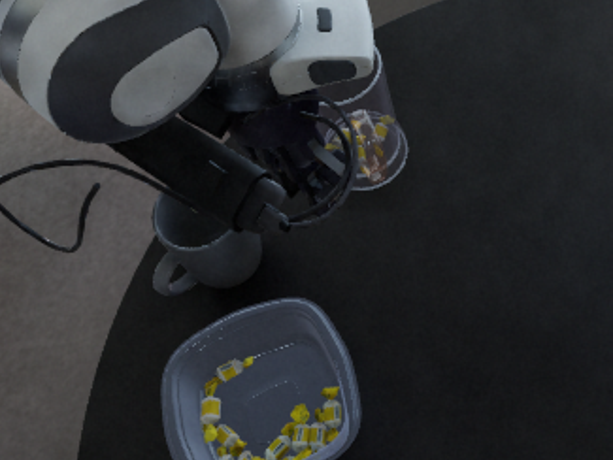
Point <491, 229> lies at roughly 927 mm from the camera.
The depth of the clear plastic container at <298, 334> is 913 mm.
Between point <457, 438> and point <185, 230>, the object deeper in the scene is point <185, 230>.
Point <321, 413> sits deeper in the scene than point <17, 78>, by 341 mm.
